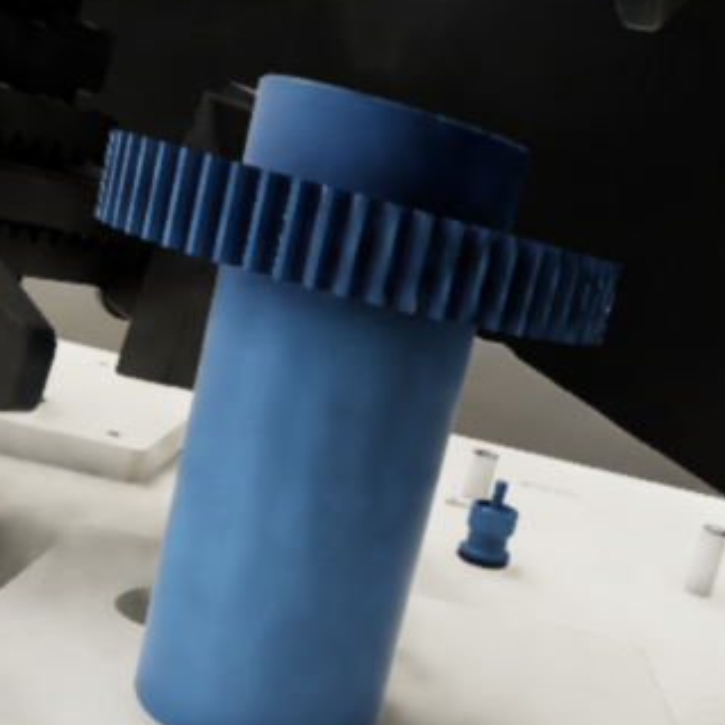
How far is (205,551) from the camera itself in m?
0.131

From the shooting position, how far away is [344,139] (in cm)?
12.0

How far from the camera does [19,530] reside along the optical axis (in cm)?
23.1

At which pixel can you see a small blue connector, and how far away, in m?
[498,523], 0.266 m

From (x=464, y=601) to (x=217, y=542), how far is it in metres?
0.123

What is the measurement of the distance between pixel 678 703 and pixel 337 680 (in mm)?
104

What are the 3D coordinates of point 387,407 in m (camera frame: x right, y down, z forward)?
(0.003, 0.005, 0.127)

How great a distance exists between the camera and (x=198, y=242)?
0.112m

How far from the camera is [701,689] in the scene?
216 millimetres

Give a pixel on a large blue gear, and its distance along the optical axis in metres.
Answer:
(426,173), 0.121 metres

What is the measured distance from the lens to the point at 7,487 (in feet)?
0.841

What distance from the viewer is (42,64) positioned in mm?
224

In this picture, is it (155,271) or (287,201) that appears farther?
(155,271)

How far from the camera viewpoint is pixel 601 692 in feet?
0.562

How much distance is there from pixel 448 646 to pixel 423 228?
9.4cm

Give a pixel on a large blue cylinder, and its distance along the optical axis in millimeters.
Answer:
[248,607], 129 millimeters

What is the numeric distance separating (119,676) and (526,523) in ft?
0.625

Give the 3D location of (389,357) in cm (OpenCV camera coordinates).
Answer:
(0.3, 0.0, 12.5)
